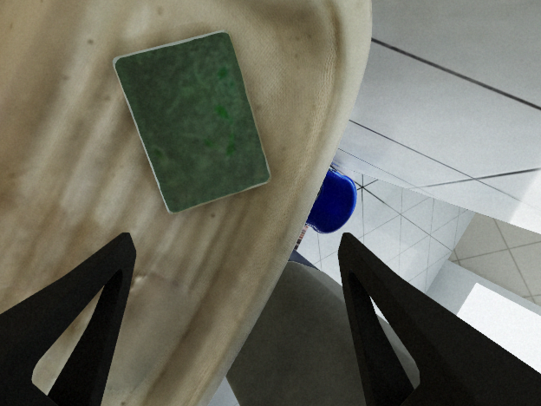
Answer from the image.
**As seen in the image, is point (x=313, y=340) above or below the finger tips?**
Below.

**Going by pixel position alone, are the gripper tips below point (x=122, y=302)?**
No.

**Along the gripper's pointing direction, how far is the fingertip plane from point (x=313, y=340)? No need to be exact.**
Approx. 5 cm.

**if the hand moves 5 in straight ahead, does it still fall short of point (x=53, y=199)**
no

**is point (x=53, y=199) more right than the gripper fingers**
no

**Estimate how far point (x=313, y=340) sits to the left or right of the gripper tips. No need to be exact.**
7 cm right.

